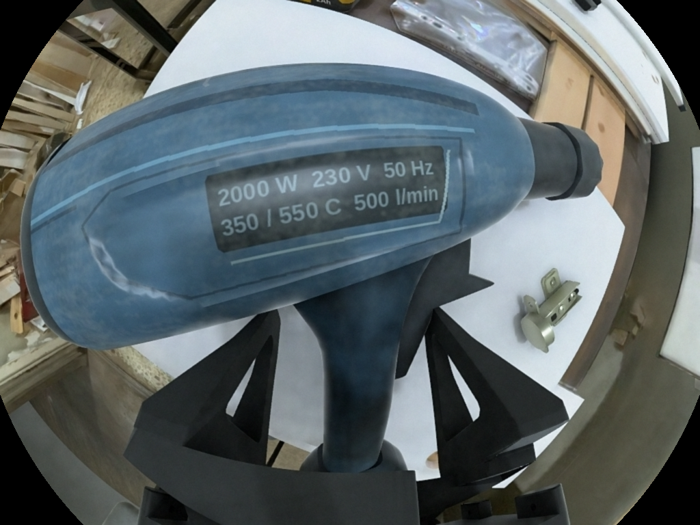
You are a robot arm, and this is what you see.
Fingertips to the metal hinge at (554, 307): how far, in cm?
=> 16.5
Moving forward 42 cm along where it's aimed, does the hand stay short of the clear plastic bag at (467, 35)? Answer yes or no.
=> no
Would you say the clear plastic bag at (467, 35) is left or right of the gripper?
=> right
